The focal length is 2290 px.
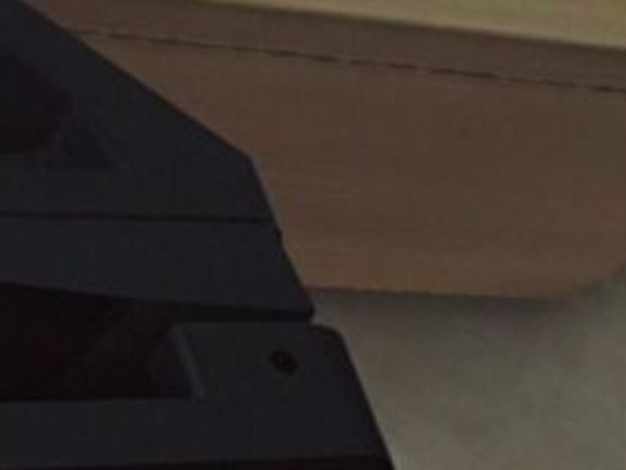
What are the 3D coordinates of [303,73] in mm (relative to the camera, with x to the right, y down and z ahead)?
(-1, -21, 301)

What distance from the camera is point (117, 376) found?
20.0cm

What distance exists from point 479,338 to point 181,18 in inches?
5.23

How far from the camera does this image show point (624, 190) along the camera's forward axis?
35.7 cm

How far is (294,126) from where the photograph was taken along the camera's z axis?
1.036 feet

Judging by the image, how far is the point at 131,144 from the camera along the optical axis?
0.204 meters

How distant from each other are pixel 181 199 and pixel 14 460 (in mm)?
39

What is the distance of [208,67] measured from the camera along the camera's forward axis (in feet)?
0.966

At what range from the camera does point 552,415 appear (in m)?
0.393

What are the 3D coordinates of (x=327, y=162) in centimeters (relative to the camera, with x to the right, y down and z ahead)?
(0.2, -1.0, 32.9)

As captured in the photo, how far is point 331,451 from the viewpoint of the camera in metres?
0.183

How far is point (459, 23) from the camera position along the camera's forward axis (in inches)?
11.59

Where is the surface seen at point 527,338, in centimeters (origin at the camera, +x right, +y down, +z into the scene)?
(3.7, 1.8, 39.8)

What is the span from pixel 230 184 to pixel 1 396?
28 mm

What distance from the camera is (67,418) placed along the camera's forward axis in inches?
6.81
